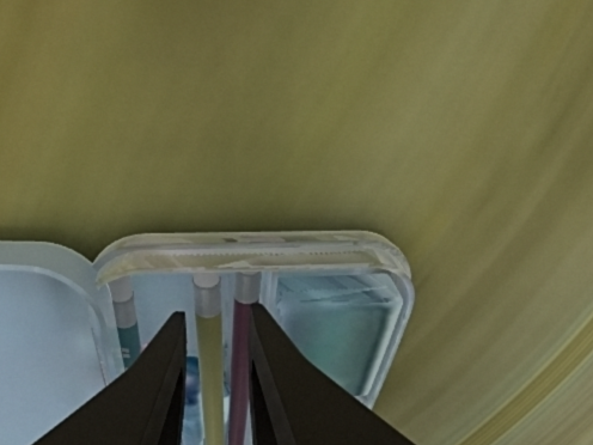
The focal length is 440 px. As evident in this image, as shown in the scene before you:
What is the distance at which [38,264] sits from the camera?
0.091 metres

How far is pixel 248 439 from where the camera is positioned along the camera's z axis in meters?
0.156

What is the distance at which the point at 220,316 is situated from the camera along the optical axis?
11.5 centimetres

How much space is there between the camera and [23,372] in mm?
121

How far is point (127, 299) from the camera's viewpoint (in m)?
0.114

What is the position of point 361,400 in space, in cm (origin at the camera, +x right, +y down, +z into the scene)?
(2.5, 6.3, 14.7)

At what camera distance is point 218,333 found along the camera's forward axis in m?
0.116

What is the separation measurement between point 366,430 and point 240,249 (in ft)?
0.206

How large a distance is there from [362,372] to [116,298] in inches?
3.18

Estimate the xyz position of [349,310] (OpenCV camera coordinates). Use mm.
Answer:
(15, 24, 120)

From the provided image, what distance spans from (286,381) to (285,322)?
0.157 ft

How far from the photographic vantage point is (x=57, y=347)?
117 mm

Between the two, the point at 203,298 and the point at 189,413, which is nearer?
the point at 203,298

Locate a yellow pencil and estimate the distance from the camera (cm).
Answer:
(205, 334), 11.5 cm

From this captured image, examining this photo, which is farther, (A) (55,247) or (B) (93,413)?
(A) (55,247)

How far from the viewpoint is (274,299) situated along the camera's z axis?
0.372ft

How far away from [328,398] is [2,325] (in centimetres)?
10.5

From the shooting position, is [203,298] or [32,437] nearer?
[203,298]
